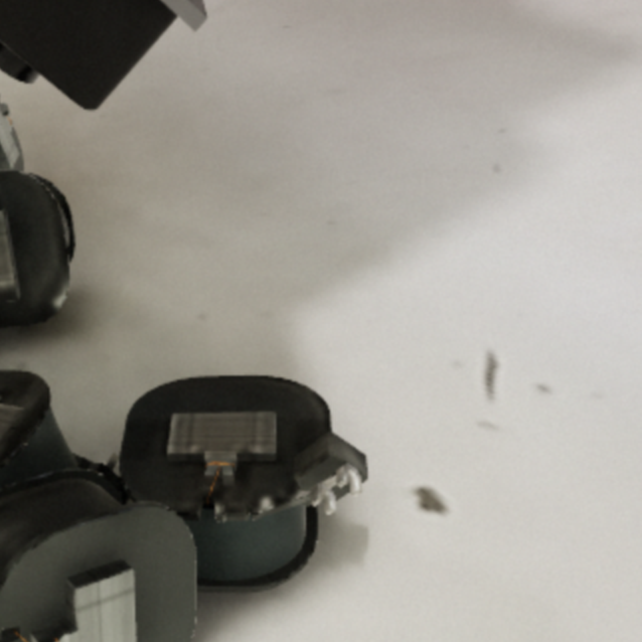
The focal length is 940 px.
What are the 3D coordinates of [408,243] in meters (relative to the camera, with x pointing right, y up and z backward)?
(0.020, 0.018, -0.235)

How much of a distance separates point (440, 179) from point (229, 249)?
2.43 inches

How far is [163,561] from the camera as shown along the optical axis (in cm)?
12.6

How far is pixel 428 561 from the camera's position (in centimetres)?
15.5

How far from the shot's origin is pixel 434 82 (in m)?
0.31

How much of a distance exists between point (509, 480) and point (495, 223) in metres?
0.09

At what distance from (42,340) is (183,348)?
3.3 cm

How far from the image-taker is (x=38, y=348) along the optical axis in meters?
0.20

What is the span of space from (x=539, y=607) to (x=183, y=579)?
5.6 centimetres

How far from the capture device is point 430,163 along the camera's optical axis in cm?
26.8

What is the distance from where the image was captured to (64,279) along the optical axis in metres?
0.20

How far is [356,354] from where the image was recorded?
200 mm

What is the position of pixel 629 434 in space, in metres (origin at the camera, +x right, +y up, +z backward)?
(0.054, -0.021, -0.181)

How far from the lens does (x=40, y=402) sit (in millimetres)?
147

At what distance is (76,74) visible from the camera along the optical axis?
11.0cm

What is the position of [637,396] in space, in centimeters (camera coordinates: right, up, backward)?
(5.8, -1.5, -18.9)
